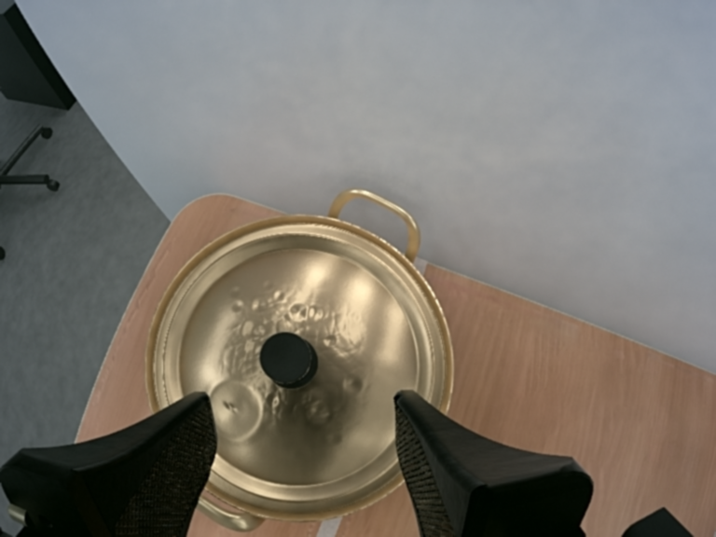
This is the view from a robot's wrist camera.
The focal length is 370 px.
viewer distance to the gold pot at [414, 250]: 20.3 cm
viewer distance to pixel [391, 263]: 21.0 cm
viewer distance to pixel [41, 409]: 83.8 cm
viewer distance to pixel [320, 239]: 21.3 cm
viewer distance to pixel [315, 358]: 18.1 cm
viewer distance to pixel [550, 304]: 27.5 cm
